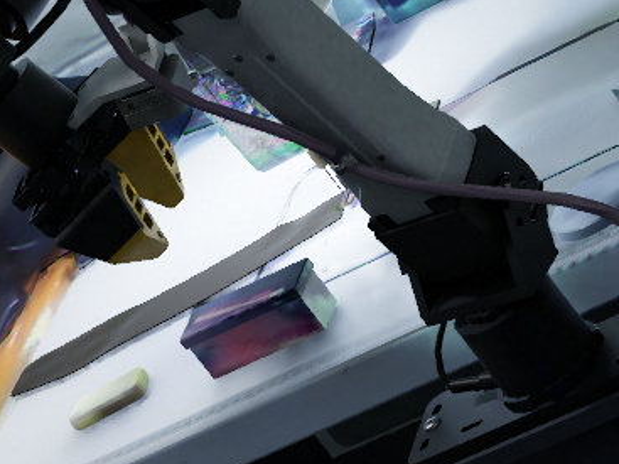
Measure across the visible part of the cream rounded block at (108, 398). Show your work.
True size ≈ 6.2 cm
Edge pixels: (69, 420), (149, 377)
Size in the image = √((149 − 69)² + (420 − 377)²) = 91 px
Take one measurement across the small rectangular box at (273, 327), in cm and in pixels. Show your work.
True size ≈ 9.8 cm
Edge pixels: (207, 369), (330, 292)
Size in the image = √((330 − 207)² + (369 − 292)²) = 145 px
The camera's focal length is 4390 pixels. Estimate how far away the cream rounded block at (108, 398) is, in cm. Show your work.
Distance = focal length × true size ÷ size in the image = 4390 × 6.2 ÷ 91 = 299.1 cm
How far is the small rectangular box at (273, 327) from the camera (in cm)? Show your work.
Distance = focal length × true size ÷ size in the image = 4390 × 9.8 ÷ 145 = 296.7 cm
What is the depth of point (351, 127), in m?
2.44
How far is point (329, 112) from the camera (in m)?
2.44
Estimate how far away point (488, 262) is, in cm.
250.0
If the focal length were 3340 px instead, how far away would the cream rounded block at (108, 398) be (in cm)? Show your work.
Distance = focal length × true size ÷ size in the image = 3340 × 6.2 ÷ 91 = 227.6 cm
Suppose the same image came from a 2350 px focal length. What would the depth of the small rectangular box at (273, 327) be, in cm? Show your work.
Distance = focal length × true size ÷ size in the image = 2350 × 9.8 ÷ 145 = 158.8 cm
